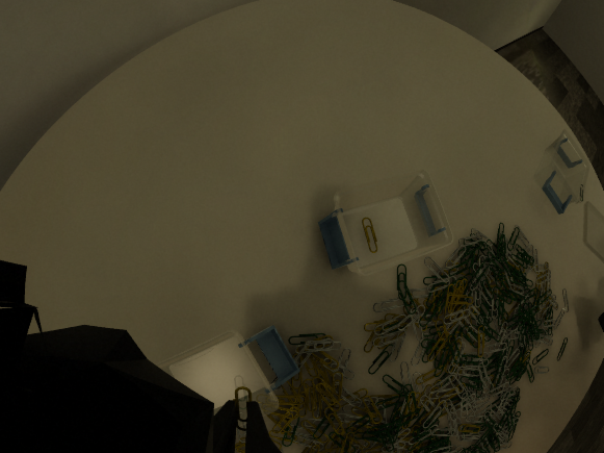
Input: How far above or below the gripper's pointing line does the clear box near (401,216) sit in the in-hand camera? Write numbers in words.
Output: sixty-six millimetres up
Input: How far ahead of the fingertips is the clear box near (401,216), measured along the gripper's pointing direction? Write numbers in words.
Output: one hundred thirty-one millimetres
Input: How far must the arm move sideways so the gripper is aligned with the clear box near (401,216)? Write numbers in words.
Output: one hundred twenty-one millimetres right
